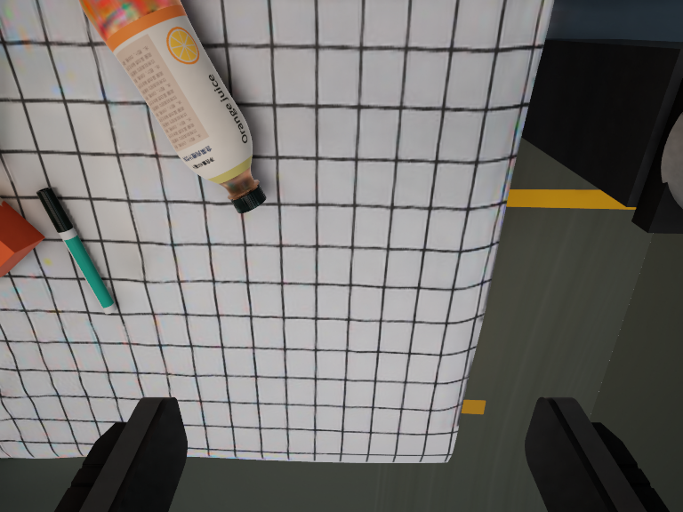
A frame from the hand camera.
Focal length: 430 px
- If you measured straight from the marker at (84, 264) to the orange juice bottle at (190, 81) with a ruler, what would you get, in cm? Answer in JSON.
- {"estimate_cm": 24.9}
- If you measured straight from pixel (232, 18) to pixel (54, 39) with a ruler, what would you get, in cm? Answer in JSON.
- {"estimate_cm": 15.4}
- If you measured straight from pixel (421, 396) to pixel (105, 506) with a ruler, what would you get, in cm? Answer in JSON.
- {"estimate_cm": 51.0}
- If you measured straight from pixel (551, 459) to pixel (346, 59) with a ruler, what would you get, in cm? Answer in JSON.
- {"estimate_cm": 34.4}
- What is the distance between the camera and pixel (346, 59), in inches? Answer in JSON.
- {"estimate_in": 14.2}
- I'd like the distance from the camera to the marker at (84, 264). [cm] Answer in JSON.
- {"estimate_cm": 45.1}
